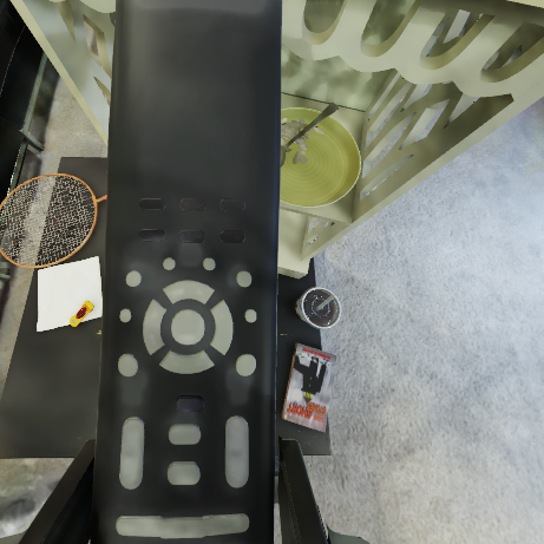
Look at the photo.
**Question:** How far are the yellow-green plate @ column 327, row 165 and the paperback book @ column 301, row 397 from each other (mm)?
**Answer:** 568 millimetres

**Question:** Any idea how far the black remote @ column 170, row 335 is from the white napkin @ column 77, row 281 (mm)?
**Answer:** 821 millimetres

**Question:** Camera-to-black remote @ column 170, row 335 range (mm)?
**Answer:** 86 millimetres

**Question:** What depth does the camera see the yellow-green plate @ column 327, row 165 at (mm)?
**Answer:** 457 millimetres

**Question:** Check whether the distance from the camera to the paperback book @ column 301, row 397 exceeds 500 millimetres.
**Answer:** yep

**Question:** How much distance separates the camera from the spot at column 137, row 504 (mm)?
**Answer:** 88 millimetres

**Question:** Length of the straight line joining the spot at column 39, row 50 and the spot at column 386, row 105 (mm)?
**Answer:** 1631 millimetres

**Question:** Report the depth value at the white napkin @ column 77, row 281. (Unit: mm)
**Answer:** 723 millimetres

